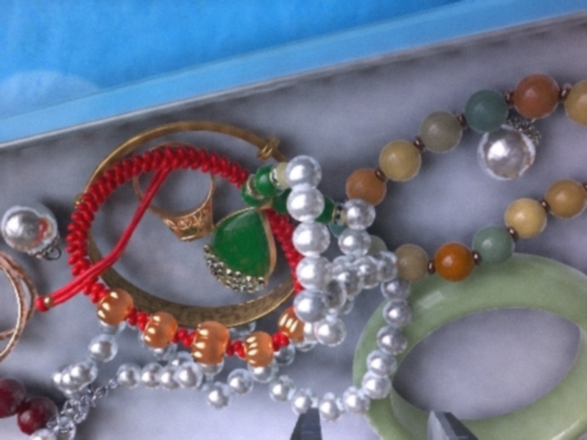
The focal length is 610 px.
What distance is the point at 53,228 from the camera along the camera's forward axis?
16.0cm

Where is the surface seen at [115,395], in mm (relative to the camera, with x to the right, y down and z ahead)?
(-60, 59, 203)

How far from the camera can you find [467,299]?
0.160 meters

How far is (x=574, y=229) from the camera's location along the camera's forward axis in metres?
0.170

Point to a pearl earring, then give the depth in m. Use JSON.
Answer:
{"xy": [515, 135], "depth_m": 0.144}

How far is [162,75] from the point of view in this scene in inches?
5.79

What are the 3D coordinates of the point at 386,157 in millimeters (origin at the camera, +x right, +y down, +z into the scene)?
(23, -15, 148)

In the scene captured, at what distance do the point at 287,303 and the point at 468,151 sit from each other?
69mm

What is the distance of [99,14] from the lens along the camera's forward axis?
0.142m

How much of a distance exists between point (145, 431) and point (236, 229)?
0.315 ft

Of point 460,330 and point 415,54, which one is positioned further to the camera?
point 460,330

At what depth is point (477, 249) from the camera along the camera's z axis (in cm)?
15.5

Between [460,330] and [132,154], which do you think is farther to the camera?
[460,330]

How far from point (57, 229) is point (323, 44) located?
9.1 cm

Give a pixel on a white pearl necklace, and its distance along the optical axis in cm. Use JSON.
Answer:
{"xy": [288, 189], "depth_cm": 15.4}

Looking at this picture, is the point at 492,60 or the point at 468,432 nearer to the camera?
the point at 468,432

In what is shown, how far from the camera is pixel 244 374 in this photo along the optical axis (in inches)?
7.23

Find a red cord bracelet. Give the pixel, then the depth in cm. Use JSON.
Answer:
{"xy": [209, 338], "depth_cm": 15.6}

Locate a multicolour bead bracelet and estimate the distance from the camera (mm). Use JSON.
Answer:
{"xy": [433, 134], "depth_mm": 145}

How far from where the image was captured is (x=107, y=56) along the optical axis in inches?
5.80

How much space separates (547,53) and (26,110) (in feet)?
0.422

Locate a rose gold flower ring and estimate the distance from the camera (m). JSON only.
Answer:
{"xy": [9, 264], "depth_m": 0.169}
